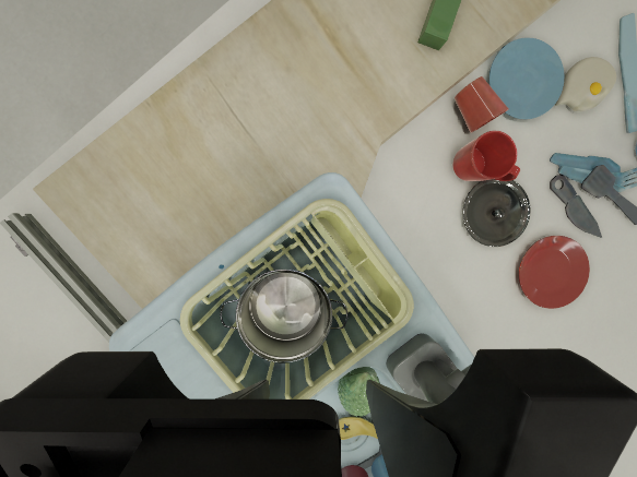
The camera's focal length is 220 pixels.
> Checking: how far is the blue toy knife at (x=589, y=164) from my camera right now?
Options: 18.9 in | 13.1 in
13.1 in
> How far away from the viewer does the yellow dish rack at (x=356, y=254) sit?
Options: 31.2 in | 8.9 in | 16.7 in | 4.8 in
8.9 in
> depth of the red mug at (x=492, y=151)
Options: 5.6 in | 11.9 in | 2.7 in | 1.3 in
11.9 in
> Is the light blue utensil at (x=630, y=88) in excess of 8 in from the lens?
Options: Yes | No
Yes
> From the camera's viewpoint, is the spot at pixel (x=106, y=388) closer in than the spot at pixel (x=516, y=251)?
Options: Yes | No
Yes
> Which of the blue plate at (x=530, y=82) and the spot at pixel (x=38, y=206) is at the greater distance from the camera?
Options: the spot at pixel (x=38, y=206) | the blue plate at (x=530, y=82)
the blue plate at (x=530, y=82)
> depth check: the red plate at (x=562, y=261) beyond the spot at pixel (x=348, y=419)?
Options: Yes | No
Yes
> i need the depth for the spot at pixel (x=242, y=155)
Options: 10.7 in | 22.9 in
10.7 in
